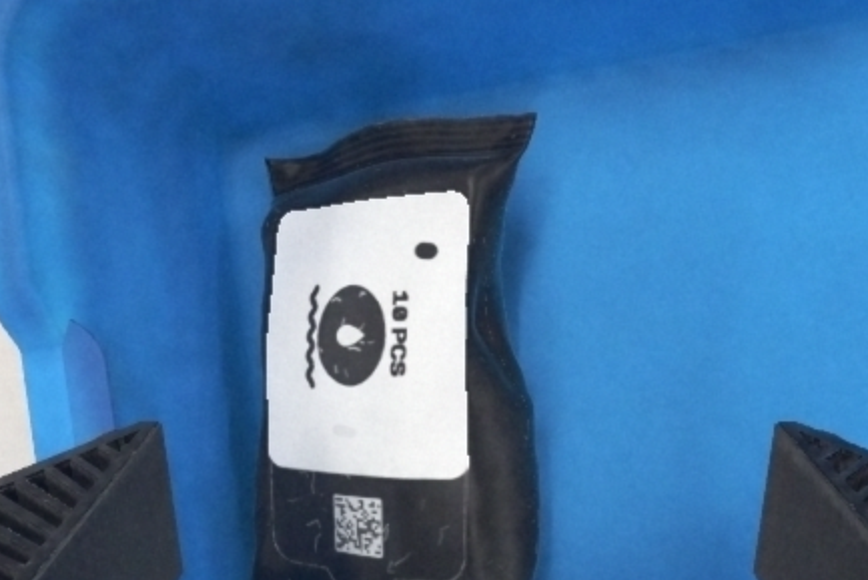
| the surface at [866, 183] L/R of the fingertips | right |
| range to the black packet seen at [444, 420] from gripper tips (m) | 0.046 |
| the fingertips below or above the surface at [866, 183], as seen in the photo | below |
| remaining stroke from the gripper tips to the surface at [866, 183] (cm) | 10.0 |
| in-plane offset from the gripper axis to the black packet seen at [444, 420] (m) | left 0.005 / down 0.015 |
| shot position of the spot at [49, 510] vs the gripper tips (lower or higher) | lower |
